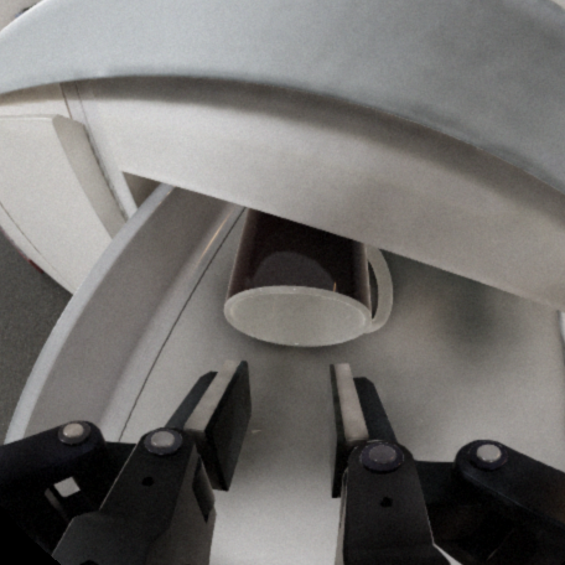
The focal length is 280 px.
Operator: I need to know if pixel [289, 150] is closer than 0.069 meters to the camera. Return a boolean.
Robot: false
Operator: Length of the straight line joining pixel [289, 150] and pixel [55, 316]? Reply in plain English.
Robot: Estimated: 1.255 meters.
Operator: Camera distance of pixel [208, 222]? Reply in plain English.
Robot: Depth: 0.220 meters.
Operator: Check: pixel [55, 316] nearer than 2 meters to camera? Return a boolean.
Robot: true
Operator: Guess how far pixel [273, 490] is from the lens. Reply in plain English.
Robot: It's about 0.139 meters away.
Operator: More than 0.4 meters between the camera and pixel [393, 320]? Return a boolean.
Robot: false
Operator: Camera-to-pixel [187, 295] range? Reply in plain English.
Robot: Looks like 0.203 meters.
